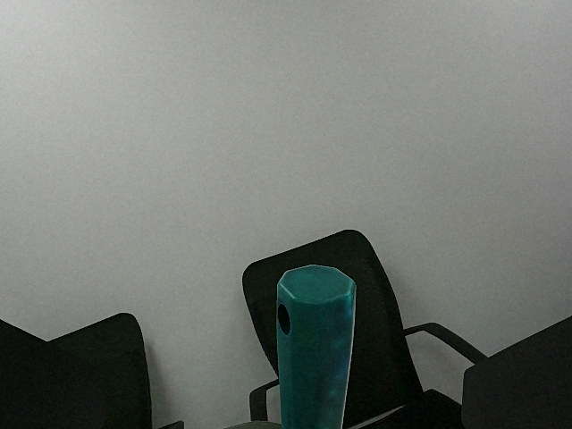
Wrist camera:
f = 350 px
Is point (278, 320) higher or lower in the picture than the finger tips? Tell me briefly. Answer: In the picture, point (278, 320) appears higher than the finger tips.
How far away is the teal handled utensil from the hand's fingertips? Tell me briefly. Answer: 36 mm, roughly.
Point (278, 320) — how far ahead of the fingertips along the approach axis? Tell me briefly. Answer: Looks like 35 mm.
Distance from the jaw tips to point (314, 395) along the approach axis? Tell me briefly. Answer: 30 mm or so.
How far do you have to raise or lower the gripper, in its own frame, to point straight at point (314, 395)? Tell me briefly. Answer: Around 21 mm down, I think.
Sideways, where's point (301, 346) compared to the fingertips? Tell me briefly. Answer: 5 mm right.
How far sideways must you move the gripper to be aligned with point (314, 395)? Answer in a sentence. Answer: I'd say 9 mm right.
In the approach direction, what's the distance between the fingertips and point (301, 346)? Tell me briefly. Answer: Close to 27 mm.
